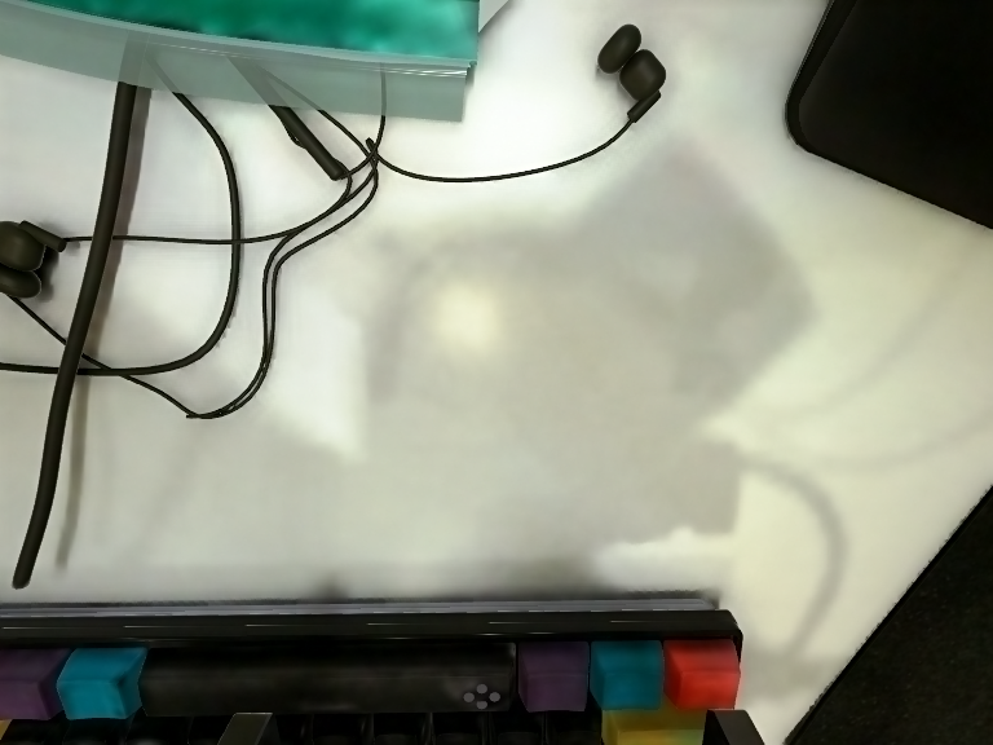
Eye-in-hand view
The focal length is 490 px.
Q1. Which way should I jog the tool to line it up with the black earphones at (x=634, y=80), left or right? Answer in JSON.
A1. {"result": "right"}

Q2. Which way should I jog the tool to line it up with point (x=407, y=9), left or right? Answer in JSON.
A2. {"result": "left"}

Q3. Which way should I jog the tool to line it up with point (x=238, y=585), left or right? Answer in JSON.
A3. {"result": "left"}

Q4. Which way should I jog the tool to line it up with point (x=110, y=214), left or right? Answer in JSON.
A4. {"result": "left"}

